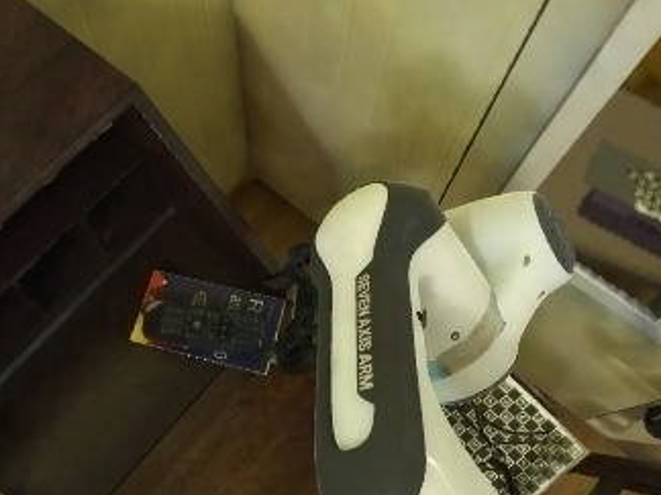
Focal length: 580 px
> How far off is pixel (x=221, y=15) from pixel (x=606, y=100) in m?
It's about 0.762 m.
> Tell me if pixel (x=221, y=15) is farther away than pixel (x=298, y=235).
No.
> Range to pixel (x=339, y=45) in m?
Looks like 1.119 m.
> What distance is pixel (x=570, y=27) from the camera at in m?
0.804 m, roughly.
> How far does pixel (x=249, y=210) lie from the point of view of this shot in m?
1.781 m, roughly.
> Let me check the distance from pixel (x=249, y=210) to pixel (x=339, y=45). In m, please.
Close to 0.758 m.
